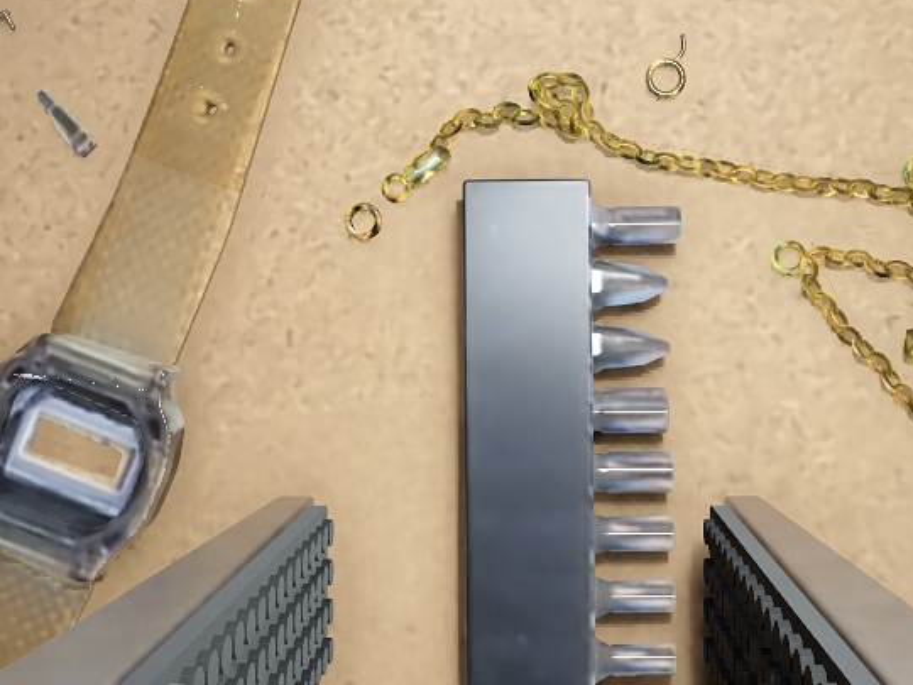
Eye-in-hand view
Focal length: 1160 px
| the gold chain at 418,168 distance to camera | 159 mm |
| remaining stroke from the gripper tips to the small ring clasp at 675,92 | 15 mm |
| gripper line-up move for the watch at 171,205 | left 48 mm, then up 48 mm |
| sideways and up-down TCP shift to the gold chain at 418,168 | left 14 mm, then up 53 mm |
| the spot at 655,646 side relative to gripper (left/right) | right |
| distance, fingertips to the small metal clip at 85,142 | 85 mm |
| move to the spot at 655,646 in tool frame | right 18 mm, then down 11 mm, then forward 11 mm |
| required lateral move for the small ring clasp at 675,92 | right |
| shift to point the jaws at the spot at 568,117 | right 7 mm, then up 61 mm |
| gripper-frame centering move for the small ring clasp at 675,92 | right 21 mm, then up 64 mm |
